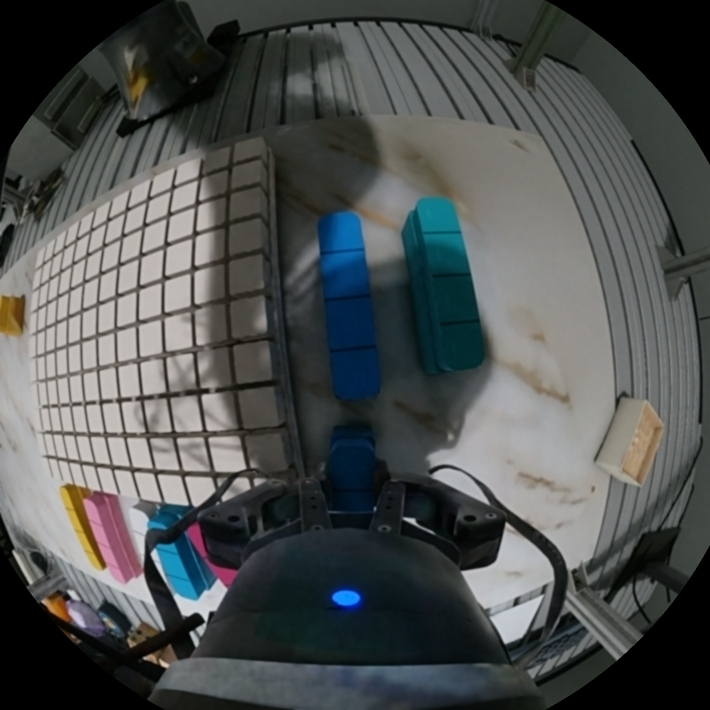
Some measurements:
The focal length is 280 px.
camera-to-surface at (x=259, y=490) distance = 5 in
the pink building block at (x=100, y=503) camera depth = 7 in
Euclidean distance the long blue building block at (x=349, y=299) to the long teal building block at (x=450, y=266) = 3 in
the long teal building block at (x=450, y=266) depth = 7 in
sensor-to-surface at (x=461, y=310) distance = 7 in
Euclidean distance the surface at (x=259, y=490) to the small square box at (x=635, y=449) = 15 in
